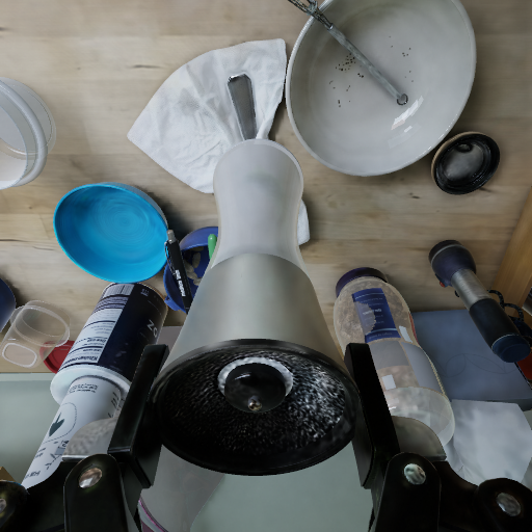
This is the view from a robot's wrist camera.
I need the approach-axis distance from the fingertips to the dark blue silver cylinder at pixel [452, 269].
0.231 m

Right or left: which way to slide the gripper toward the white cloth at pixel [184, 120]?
left

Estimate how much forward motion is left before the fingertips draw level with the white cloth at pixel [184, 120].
0.276 m

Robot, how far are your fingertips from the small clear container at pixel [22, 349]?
0.432 m

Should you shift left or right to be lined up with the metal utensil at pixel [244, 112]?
left

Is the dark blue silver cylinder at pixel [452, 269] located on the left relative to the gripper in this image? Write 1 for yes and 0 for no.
0

